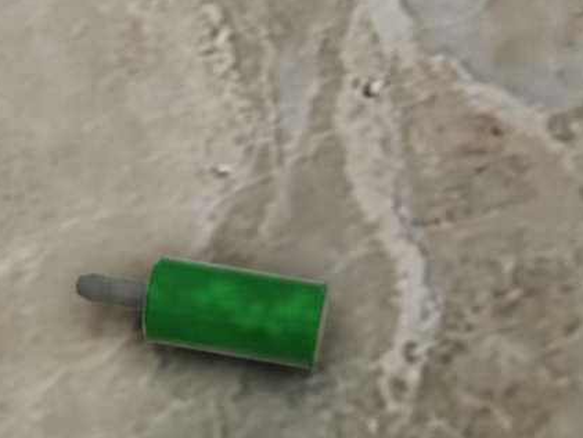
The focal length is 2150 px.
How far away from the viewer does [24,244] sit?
38.4 cm

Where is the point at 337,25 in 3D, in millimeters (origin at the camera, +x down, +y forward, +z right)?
(-37, 408, 9)

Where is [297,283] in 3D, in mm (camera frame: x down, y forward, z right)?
(11, 365, 1)

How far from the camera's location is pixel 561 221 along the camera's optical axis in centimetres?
38.6

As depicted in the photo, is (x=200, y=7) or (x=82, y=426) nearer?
(x=82, y=426)

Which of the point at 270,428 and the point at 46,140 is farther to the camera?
the point at 46,140

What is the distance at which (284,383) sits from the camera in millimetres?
370

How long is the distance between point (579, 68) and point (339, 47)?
0.045 metres

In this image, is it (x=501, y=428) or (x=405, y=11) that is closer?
(x=501, y=428)

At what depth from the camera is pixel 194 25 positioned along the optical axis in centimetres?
40.8

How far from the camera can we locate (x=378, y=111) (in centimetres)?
39.8

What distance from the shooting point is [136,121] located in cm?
39.7

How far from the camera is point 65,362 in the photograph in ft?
1.221

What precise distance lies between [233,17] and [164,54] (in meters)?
0.015

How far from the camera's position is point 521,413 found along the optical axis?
36.7 cm

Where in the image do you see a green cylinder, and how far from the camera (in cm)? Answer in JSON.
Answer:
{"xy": [256, 325], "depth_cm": 36.1}

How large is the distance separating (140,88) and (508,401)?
92 mm
